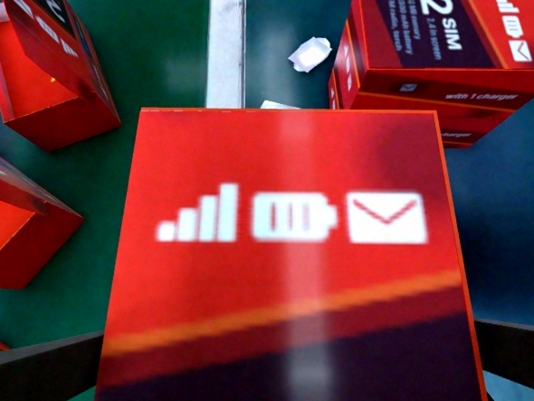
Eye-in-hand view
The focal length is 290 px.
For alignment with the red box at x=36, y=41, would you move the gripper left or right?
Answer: Left.
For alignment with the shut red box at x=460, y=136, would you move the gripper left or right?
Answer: Right.
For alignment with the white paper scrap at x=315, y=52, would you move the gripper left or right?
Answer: Right.
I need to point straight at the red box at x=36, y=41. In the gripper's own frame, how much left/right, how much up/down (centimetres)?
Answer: Left: 17.0 cm / up: 14.2 cm.
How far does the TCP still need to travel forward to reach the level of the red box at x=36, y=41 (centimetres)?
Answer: ~14.0 cm.
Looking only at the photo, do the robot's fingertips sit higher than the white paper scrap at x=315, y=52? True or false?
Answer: False.
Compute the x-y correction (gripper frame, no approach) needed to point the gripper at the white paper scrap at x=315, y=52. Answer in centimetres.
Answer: Right: 4.7 cm / up: 18.7 cm.
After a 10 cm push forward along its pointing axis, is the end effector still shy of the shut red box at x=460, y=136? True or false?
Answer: True.
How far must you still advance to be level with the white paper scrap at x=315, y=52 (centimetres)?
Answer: ~27.2 cm.
